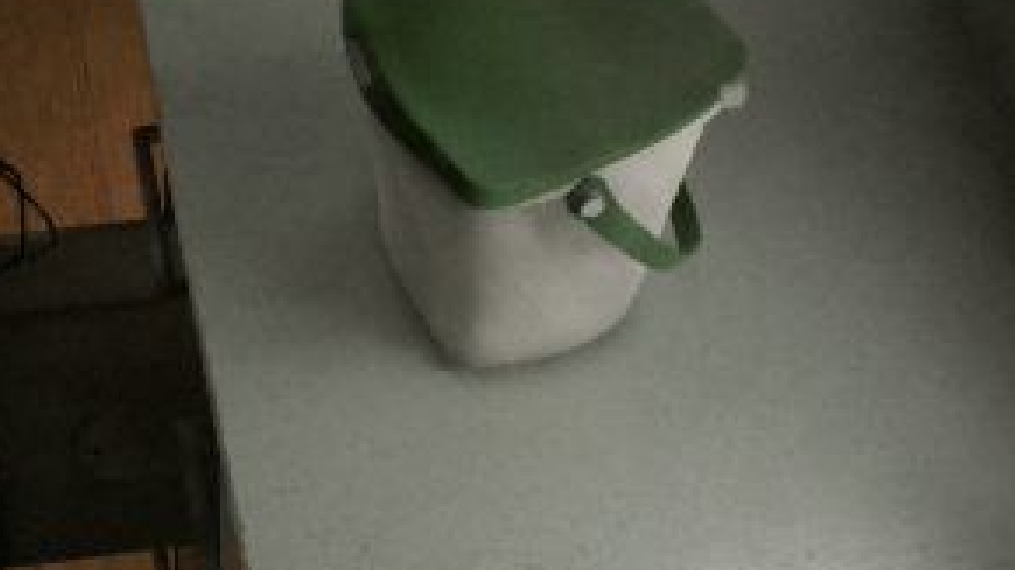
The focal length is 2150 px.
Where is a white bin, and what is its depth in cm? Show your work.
Location: (596, 68)
Endpoints: (371, 143), (744, 66)
Apparent size = √((744 - 371)² + (143 - 66)²) = 381 px
Real size ≈ 23.9 cm
Distance = focal length × real size / apparent size = 2150 × 23.9 / 381 = 134.9 cm
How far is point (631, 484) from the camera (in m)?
1.347
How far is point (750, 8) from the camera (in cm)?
166.1
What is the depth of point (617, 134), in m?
1.244
